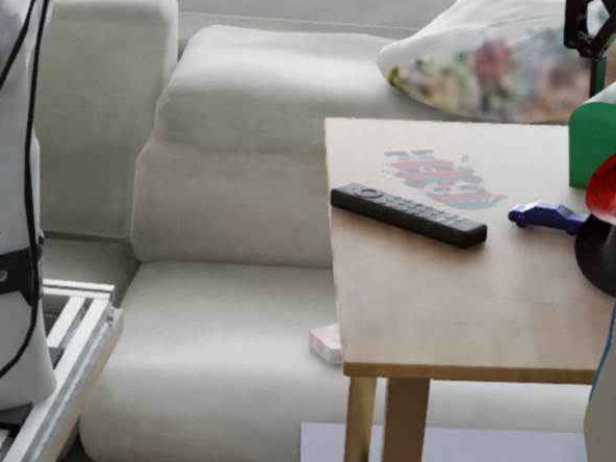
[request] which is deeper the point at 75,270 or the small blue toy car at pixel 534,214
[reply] Of the point at 75,270 and the small blue toy car at pixel 534,214, the one farther from the camera is the point at 75,270.
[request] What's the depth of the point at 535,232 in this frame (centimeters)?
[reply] The point at 535,232 lies at roughly 223 cm from the camera.
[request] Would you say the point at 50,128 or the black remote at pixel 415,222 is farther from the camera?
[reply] Given the point at 50,128 and the black remote at pixel 415,222, the farther one from the lens is the point at 50,128.
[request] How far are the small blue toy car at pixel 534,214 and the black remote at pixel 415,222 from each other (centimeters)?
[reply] Between the small blue toy car at pixel 534,214 and the black remote at pixel 415,222, the distance is 10 cm.
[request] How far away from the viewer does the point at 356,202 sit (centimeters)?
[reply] The point at 356,202 has a depth from the camera of 225 cm.
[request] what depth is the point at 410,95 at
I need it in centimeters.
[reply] From the lens, the point at 410,95 is about 358 cm away.
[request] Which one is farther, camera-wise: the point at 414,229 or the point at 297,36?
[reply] Ranking the point at 414,229 and the point at 297,36 by depth, the farther comes out as the point at 297,36.
